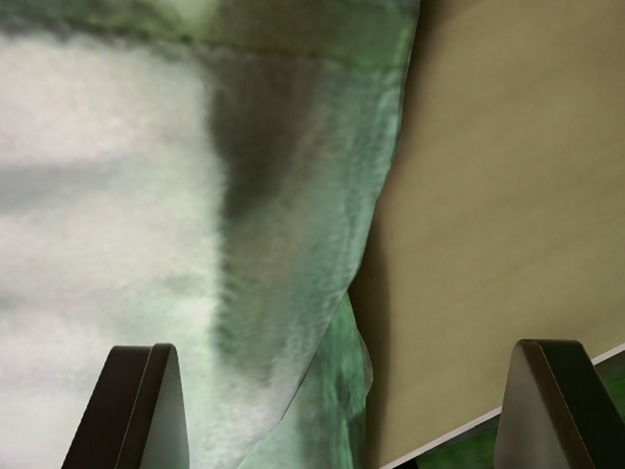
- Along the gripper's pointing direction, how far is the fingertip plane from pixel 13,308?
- 0.8cm.
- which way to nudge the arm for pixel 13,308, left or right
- Left!
